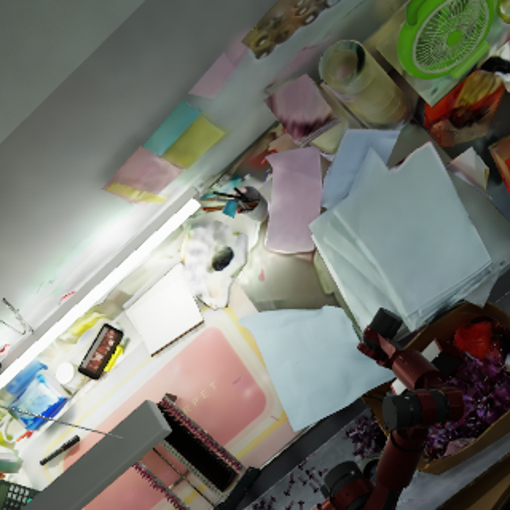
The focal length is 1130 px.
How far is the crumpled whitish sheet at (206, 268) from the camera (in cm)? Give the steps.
Real span ≈ 20.7 cm
Endpoints: (194, 296), (226, 224)
Apparent span = sqrt((226 - 194)^2 + (296 - 224)^2) = 79 px
Distance = focal length * real span / apparent span = 1130 * 20.7 / 79 = 296.1 cm
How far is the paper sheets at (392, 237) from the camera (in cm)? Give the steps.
Real span ≈ 33.9 cm
Endpoints: (342, 280), (454, 186)
Apparent span = sqrt((454 - 342)^2 + (280 - 186)^2) = 146 px
Distance = focal length * real span / apparent span = 1130 * 33.9 / 146 = 262.4 cm
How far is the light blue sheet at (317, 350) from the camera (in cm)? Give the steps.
Real span ≈ 27.3 cm
Endpoints: (296, 309), (345, 406)
Apparent span = sqrt((345 - 296)^2 + (406 - 309)^2) = 109 px
Distance = focal length * real span / apparent span = 1130 * 27.3 / 109 = 283.0 cm
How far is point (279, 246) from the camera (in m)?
2.868
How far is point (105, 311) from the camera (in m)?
3.024
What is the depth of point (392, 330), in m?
2.408
